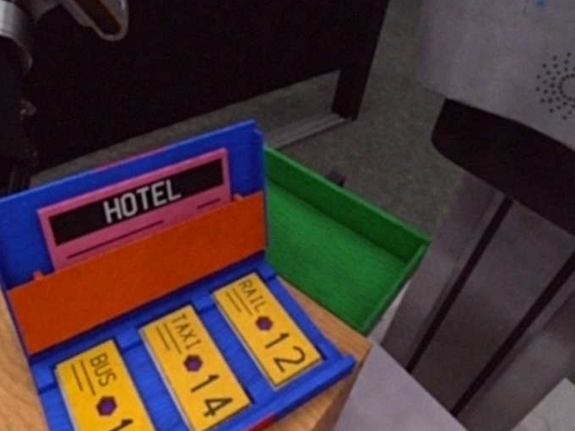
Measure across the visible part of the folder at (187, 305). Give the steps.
Real size: about 17.5 cm
Edge pixels: (27, 361), (276, 275)
Size in pixels = sqrt((276 - 27)^2 + (361 - 275)^2) = 263 px
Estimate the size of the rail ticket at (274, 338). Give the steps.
Real size: about 7.6 cm
Edge pixels: (236, 281), (298, 373)
Size in pixels = sqrt((298 - 236)^2 + (373 - 281)^2) = 111 px
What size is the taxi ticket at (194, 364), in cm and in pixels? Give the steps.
Real size: about 7.6 cm
Edge pixels: (169, 314), (223, 420)
Size in pixels = sqrt((223 - 169)^2 + (420 - 314)^2) = 119 px
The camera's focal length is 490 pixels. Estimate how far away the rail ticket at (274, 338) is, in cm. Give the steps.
Distance from the camera = focal length * real size / size in pixels = 490 * 7.6 / 111 = 33.5 cm
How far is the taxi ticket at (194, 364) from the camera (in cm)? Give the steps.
Distance from the camera = focal length * real size / size in pixels = 490 * 7.6 / 119 = 31.3 cm
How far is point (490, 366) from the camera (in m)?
0.605
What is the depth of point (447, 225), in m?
0.588
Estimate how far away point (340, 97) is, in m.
1.959
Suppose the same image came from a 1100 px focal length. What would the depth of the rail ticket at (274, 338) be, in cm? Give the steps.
Distance from the camera = focal length * real size / size in pixels = 1100 * 7.6 / 111 = 75.3 cm
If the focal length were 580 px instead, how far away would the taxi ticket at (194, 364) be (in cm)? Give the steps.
Distance from the camera = focal length * real size / size in pixels = 580 * 7.6 / 119 = 37.0 cm
